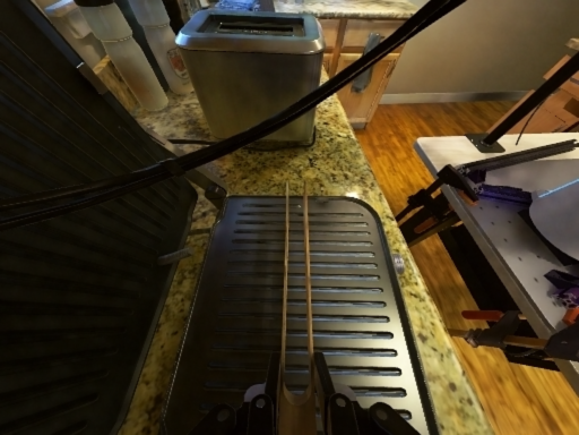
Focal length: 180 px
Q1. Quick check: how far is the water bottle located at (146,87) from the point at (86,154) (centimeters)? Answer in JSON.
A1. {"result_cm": 49.7}

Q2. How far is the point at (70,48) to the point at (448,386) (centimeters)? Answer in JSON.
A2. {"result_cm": 50.5}

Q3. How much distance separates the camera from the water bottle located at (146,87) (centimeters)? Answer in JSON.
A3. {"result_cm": 46.2}

